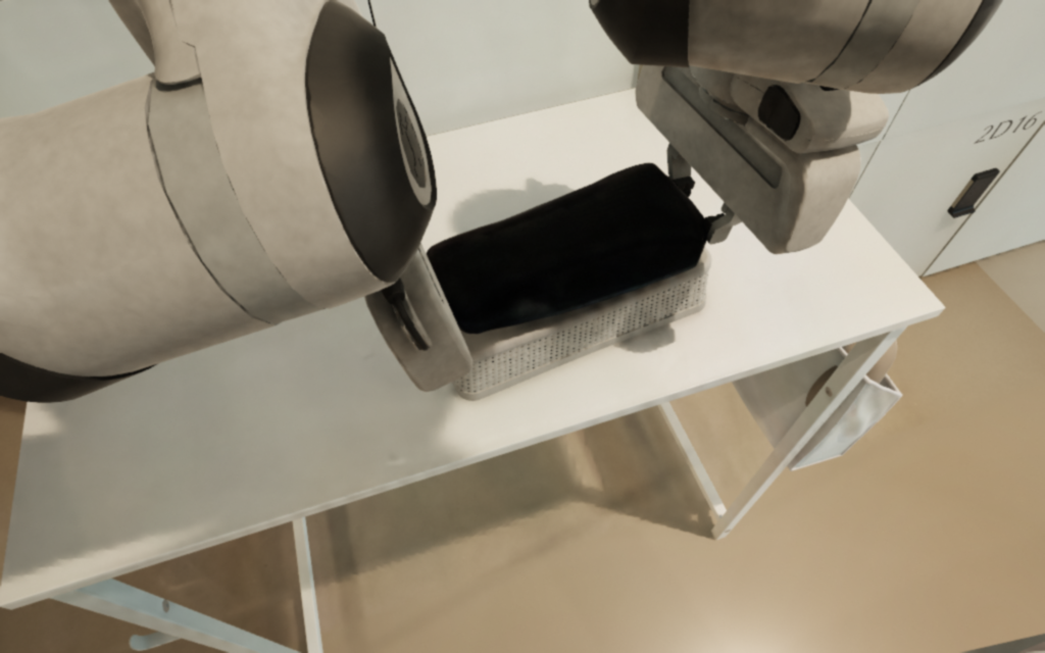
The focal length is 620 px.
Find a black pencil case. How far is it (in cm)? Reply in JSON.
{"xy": [539, 267], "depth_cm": 45.2}
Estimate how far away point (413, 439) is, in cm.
50.4
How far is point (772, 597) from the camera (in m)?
1.129
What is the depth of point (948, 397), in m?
1.343
